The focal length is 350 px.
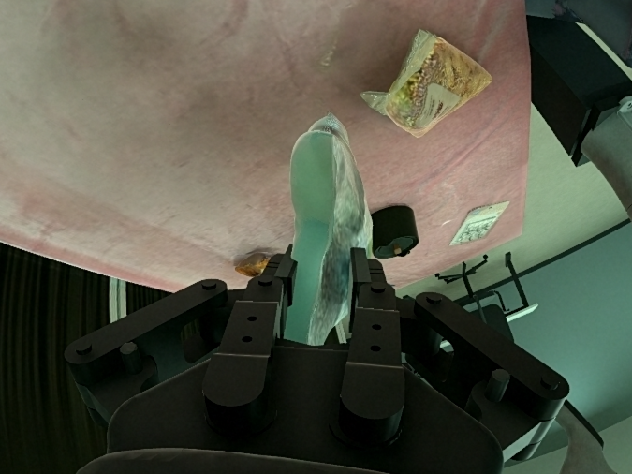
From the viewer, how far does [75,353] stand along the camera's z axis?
73 millimetres

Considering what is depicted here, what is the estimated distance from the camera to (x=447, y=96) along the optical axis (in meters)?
0.297

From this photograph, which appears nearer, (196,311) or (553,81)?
(196,311)

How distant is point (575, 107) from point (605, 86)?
0.075 metres

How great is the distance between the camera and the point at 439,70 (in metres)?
0.270

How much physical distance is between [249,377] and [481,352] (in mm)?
59

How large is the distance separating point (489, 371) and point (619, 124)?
0.580 metres

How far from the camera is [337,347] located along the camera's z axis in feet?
0.293

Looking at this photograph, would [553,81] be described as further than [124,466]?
Yes

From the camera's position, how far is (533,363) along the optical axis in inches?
2.97

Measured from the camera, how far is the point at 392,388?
62 millimetres

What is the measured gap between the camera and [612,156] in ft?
1.372

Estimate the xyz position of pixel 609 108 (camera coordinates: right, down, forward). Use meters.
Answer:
(0.459, -0.201, 0.390)

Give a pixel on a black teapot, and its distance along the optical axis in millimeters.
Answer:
(388, 217), 550 millimeters

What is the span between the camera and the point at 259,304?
3.74 inches

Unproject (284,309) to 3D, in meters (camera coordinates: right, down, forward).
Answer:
(-0.011, 0.025, 0.121)

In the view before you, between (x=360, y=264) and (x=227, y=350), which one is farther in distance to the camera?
(x=360, y=264)

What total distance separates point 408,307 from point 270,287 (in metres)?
0.047
